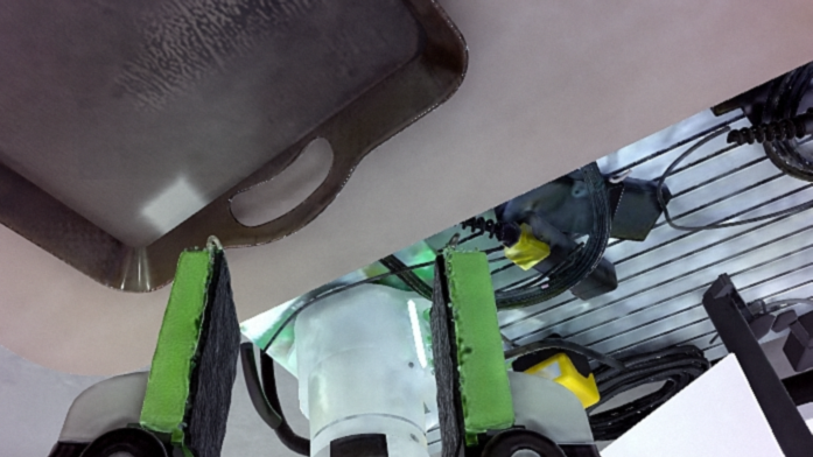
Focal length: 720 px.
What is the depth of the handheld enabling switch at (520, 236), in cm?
66.4
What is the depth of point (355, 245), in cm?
50.5
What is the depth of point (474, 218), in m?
0.634
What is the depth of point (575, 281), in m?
0.682
